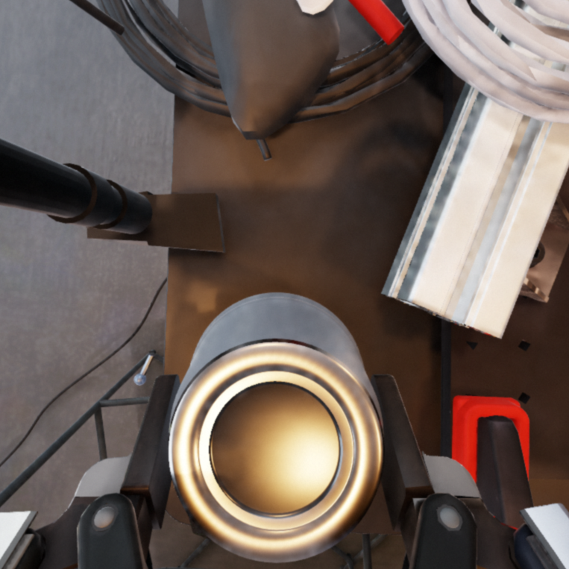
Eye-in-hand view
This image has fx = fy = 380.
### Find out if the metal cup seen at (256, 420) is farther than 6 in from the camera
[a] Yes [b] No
[b]

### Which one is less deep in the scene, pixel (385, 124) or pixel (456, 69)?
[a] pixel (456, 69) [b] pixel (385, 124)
[a]

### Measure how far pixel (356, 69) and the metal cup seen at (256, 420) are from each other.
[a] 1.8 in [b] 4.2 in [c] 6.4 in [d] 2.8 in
[c]

